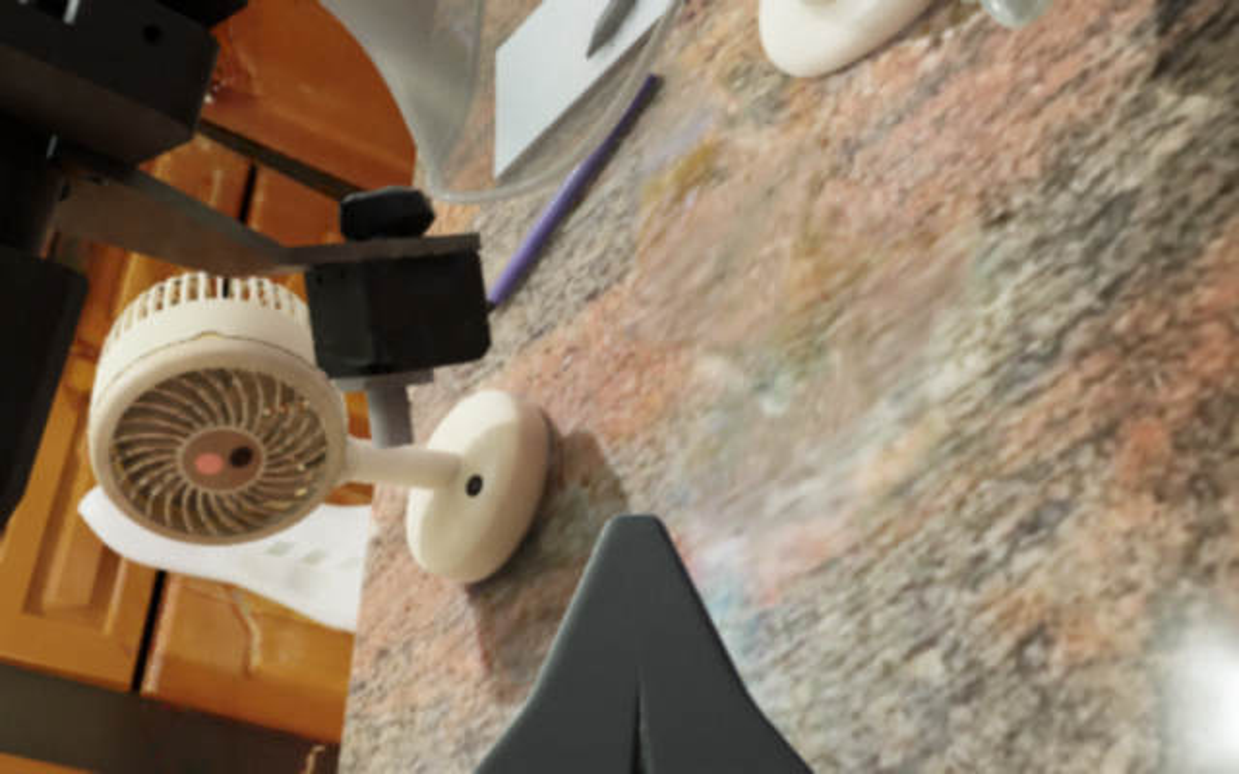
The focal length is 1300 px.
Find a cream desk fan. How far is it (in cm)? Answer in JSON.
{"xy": [161, 403], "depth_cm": 41.7}
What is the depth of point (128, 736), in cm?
151.1
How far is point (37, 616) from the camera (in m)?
1.483
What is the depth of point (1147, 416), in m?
0.301
